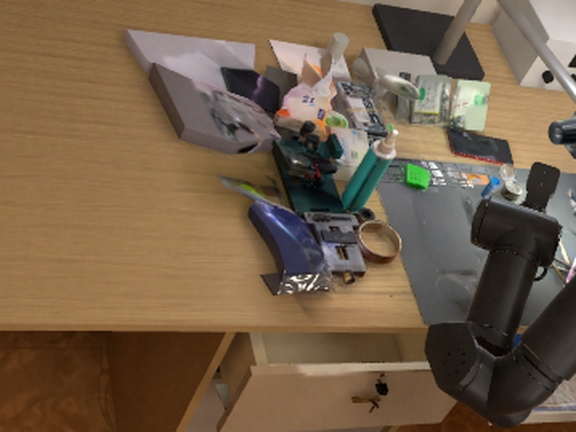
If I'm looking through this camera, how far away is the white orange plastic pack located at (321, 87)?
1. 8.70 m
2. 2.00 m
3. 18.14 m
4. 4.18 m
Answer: 2
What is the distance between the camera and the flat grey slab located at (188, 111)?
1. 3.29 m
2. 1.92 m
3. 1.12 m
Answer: 2
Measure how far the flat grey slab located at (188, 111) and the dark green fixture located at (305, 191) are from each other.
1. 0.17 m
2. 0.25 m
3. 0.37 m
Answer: 2
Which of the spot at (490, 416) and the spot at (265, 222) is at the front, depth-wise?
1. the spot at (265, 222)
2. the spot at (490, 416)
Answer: 2
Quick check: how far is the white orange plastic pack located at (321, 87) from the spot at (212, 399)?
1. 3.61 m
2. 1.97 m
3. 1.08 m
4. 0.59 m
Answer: 4
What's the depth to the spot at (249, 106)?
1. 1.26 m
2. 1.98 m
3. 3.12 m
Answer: 2
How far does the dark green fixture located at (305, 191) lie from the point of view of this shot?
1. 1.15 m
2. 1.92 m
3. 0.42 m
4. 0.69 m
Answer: 2
